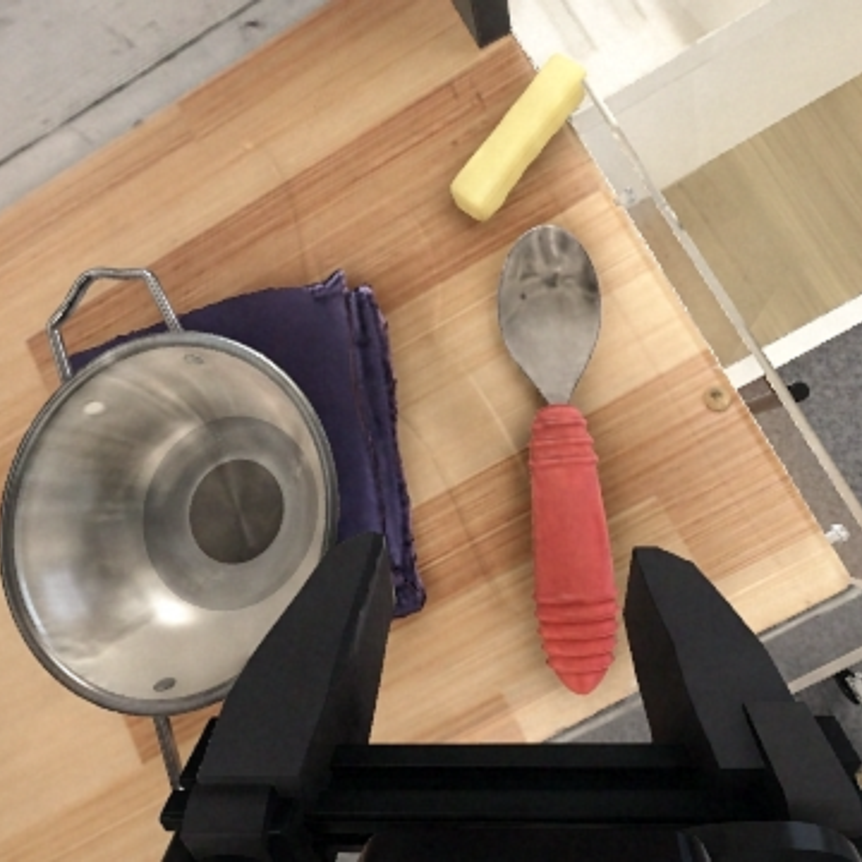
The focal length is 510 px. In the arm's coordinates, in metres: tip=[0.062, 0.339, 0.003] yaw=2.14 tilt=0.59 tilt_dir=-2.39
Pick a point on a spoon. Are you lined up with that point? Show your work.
Spoon: at (556, 300)
Going straight down, the gripper lands at: (527, 554)
Error right in the image ~ 0.010 m
Error up in the image ~ 0.078 m
Image right, in the arm's axes = (cos(yaw), sin(yaw)) = (cos(2.14), sin(2.14)) = (-0.539, 0.842)
Image up, in the arm's axes = (-sin(yaw), cos(yaw)) = (-0.842, -0.539)
Move = error right * image right + error up * image up = 0.010 * (-0.539, 0.842) + 0.078 * (-0.842, -0.539) = (-0.071, -0.034) m
New position = tip + move = (0.062, 0.339) + (-0.071, -0.034) = (-0.009, 0.305) m
Distance to move = sqrt((-0.071)**2 + (-0.034)**2) = 0.079 m
Lined up (within 0.02 m)? 0.079 >= 0.02, so no
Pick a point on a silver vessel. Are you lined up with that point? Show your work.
Silver vessel: at (226, 480)
Going straight down, the gripper lands at: (527, 554)
Error right in the image ~ -0.095 m
Error up in the image ~ 0.023 m
Image right, in the arm's axes = (cos(yaw), sin(yaw)) = (cos(2.14), sin(2.14)) = (-0.539, 0.842)
Image up, in the arm's axes = (-sin(yaw), cos(yaw)) = (-0.842, -0.539)
Move = error right * image right + error up * image up = -0.095 * (-0.539, 0.842) + 0.023 * (-0.842, -0.539) = (0.032, -0.092) m
New position = tip + move = (0.062, 0.339) + (0.032, -0.092) = (0.094, 0.247) m
Distance to move = sqrt(0.032**2 + (-0.092)**2) = 0.097 m
Lined up (within 0.02 m)? 0.097 >= 0.02, so no
